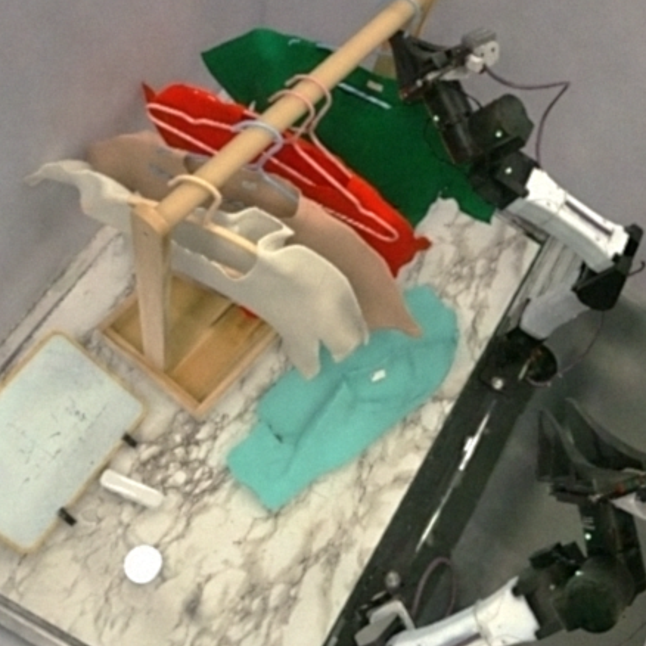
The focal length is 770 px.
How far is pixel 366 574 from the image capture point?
53.26 inches

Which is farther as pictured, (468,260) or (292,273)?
(468,260)

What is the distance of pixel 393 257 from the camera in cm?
125.9

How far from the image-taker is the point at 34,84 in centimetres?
103.2

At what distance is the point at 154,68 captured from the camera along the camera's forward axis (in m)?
1.31

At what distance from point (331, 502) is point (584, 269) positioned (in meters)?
0.60

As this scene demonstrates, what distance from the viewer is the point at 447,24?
138.4 centimetres

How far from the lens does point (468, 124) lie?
1041 mm

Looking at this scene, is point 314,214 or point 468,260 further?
point 468,260

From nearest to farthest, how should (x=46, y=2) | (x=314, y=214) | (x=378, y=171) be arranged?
1. (x=46, y=2)
2. (x=314, y=214)
3. (x=378, y=171)

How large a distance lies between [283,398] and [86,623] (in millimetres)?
483

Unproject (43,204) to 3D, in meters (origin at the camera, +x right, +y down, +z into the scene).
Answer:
(-0.424, -0.181, 1.246)

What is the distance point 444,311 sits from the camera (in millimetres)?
1536

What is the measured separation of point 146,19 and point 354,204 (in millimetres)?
409

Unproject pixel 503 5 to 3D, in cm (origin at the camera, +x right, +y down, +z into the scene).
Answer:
(30.2, -52.8, 128.6)

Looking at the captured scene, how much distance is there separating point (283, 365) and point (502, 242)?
547mm

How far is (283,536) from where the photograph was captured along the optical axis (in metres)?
1.35
